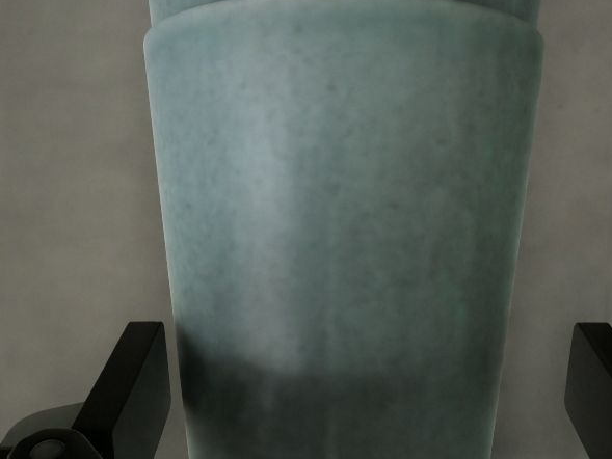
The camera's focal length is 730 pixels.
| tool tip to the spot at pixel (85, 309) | 8.2 centimeters |
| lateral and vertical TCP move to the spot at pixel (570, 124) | 6.2 centimeters right; 3.3 centimeters up |
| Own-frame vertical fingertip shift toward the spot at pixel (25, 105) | Up |
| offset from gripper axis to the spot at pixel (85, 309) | 7.5 centimeters left; 1.2 centimeters down |
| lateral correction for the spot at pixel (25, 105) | Left |
